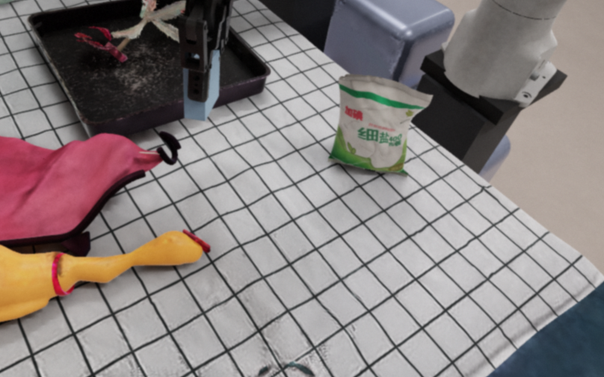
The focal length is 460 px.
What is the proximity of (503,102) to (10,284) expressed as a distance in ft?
2.36

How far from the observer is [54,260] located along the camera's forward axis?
17.77 inches

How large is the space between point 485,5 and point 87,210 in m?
0.62

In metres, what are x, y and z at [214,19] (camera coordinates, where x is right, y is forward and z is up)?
(-0.089, 0.469, 0.173)

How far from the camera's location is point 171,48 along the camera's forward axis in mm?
754

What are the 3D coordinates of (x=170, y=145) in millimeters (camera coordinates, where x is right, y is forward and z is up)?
(-152, 532, 50)

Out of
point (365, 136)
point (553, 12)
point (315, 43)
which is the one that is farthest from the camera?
point (315, 43)

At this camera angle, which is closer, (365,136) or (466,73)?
(365,136)

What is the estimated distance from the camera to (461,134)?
0.81m

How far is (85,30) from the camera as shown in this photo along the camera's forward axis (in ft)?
2.46

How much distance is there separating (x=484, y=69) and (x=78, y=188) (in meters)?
0.61

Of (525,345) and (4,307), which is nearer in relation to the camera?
(4,307)

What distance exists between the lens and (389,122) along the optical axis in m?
0.57

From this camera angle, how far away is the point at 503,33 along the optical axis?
0.69m

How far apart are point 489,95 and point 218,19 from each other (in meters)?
0.48

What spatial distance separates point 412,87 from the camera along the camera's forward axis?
1015 mm

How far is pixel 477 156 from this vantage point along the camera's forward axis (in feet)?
2.88

